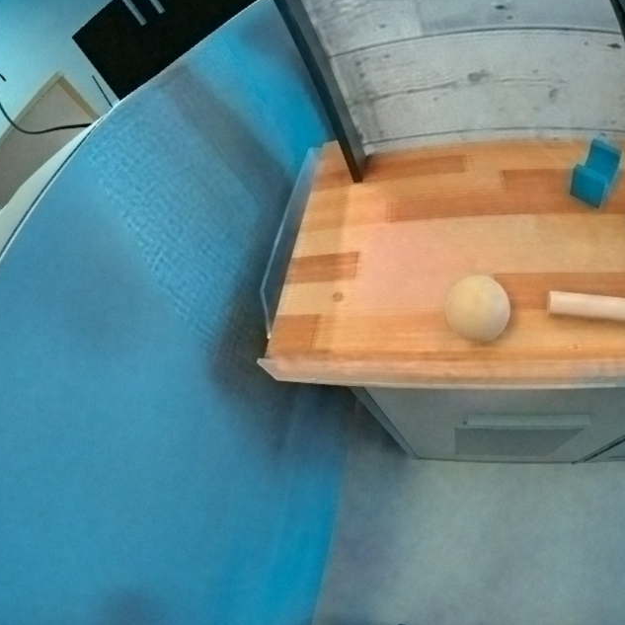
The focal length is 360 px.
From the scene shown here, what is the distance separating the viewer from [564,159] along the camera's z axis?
0.264 metres

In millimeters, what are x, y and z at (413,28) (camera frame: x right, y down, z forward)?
(86, -239, 231)

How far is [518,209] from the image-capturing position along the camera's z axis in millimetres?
257

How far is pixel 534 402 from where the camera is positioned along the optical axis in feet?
0.908

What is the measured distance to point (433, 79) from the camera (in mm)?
270

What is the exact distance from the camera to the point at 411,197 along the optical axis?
0.308m

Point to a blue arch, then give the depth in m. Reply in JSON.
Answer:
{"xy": [594, 184], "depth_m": 0.212}

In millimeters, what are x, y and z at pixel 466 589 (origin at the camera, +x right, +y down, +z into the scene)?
(298, 518, 496)

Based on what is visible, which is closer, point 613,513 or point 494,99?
point 494,99

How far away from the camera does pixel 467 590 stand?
494mm

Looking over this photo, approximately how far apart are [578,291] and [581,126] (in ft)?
0.640

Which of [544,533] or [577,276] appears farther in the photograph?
[544,533]

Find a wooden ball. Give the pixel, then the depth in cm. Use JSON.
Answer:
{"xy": [488, 304], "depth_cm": 18.9}

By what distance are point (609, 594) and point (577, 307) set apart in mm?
687

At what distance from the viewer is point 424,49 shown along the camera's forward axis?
246mm

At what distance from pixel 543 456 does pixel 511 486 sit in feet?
0.403

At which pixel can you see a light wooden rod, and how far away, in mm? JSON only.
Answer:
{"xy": [554, 300], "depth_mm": 195}

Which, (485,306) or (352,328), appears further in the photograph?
(352,328)

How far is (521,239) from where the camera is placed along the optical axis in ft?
0.798

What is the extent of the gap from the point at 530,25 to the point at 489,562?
78.9 centimetres
